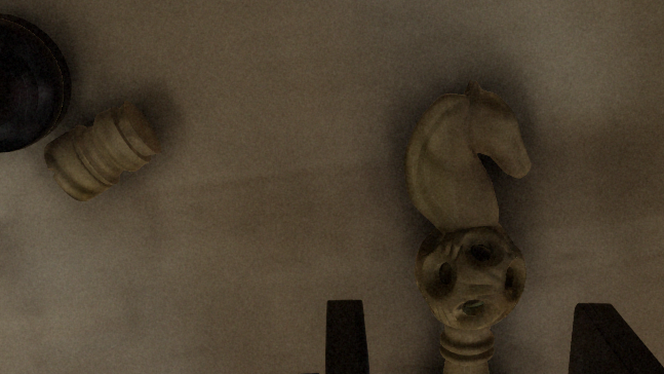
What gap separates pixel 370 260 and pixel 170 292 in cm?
5.1

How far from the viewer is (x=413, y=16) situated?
18.5cm

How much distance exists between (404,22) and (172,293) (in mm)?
88

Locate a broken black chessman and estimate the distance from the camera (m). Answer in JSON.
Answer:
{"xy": [27, 85], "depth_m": 0.177}

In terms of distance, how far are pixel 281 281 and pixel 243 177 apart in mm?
29

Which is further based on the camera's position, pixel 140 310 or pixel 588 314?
pixel 140 310

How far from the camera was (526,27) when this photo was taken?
185 mm

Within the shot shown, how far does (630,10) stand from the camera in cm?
18.4

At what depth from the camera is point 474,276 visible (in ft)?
0.582

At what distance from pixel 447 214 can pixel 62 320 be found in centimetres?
10.2

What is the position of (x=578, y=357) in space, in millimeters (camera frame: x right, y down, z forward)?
(48, 33, 159)

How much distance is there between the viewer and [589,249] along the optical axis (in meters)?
0.203

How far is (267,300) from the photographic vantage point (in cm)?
20.7

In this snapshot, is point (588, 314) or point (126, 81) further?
point (126, 81)

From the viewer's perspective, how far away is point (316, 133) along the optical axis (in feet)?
0.634

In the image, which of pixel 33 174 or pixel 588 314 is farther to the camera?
pixel 33 174

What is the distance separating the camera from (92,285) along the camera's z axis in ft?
0.675

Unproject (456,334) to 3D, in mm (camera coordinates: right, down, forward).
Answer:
(29, 34, 190)
